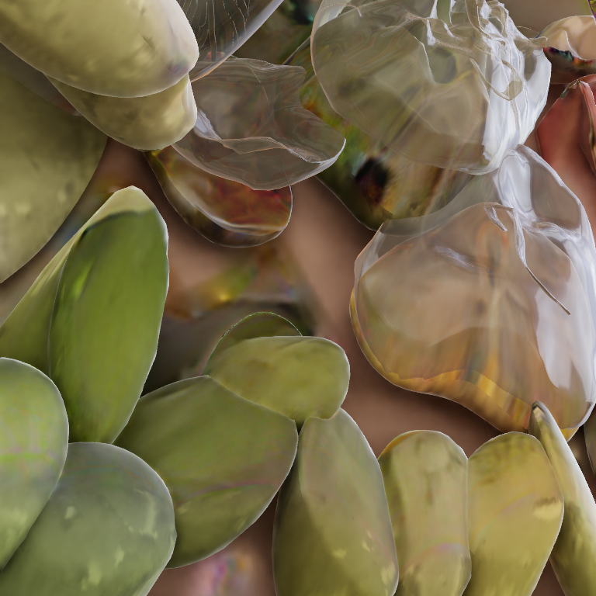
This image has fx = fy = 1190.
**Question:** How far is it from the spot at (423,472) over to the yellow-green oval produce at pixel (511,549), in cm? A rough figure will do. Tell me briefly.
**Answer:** Around 11 cm, point to point.

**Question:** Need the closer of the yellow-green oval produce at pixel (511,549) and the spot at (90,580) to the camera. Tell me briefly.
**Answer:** The spot at (90,580), by the look of it.

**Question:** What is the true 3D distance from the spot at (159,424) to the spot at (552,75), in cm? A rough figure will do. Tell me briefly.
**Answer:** About 65 cm.

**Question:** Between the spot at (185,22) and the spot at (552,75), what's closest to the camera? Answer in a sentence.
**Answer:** The spot at (185,22) is closest.

